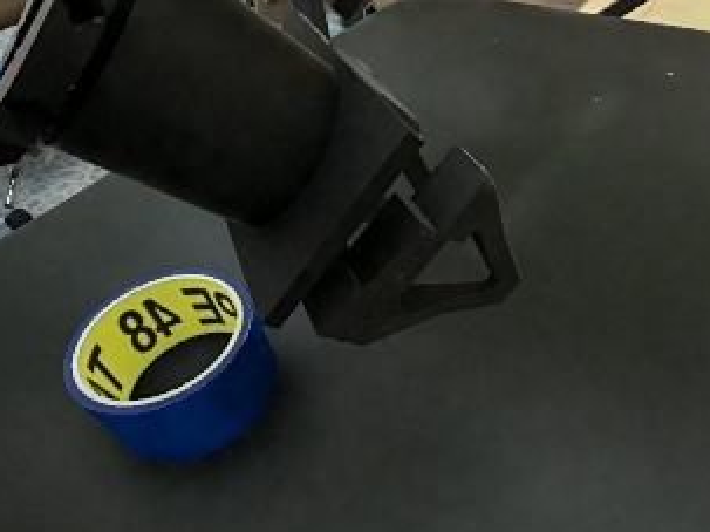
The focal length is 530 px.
How far is the blue tape roll seen at column 108, row 357 from me, looking through this camera? (Unit: inches) Answer in JSON.

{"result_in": 12.0}

Given the spot at column 275, row 160 and the spot at column 195, row 406, return the one closer to the camera. Answer in JSON.

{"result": "spot at column 275, row 160"}

distance the spot at column 195, row 406 and the blue tape roll seen at column 108, row 357
(Unit: inches) Answer in JSON.

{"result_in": 3.0}

